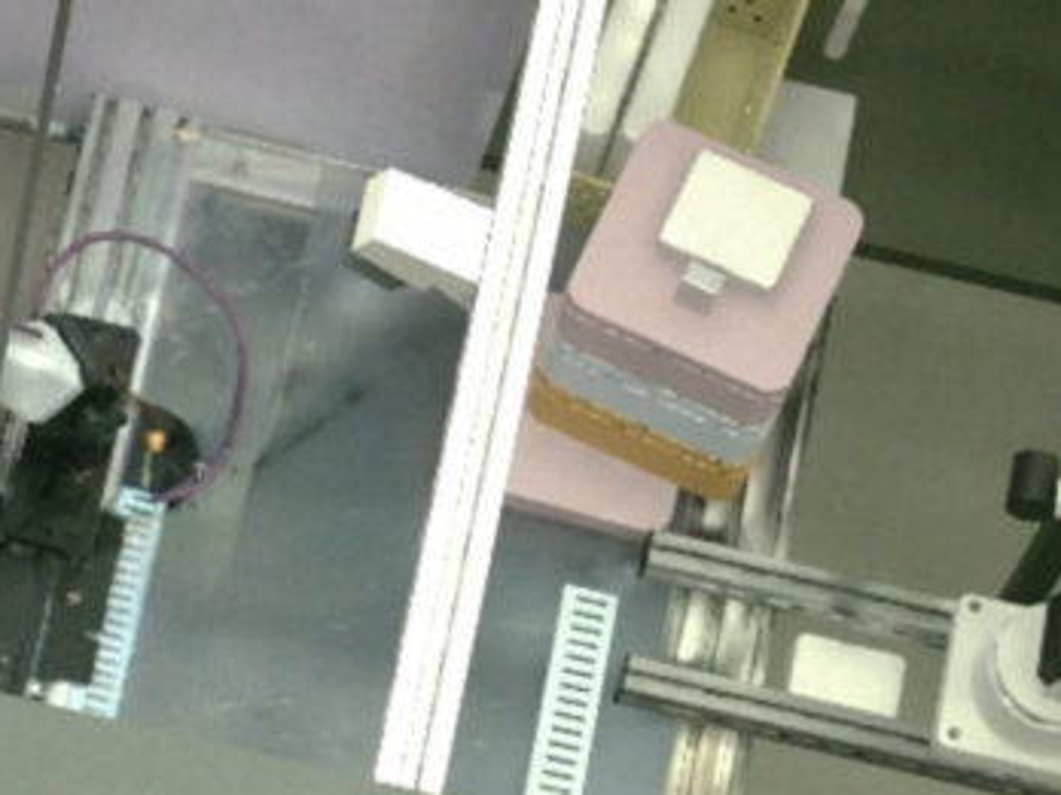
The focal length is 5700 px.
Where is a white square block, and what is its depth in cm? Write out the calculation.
Pixel: (736, 205)
Edges: (677, 196), (792, 249)
Size in the image = sqrt((792 - 677)^2 + (249 - 196)^2) = 127 px
Actual size: about 9.5 cm
Distance = focal length * actual size / size in the image = 5700 * 9.5 / 127 = 426.4 cm
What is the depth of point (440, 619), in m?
3.29
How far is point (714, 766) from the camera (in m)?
4.36
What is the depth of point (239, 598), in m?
4.37
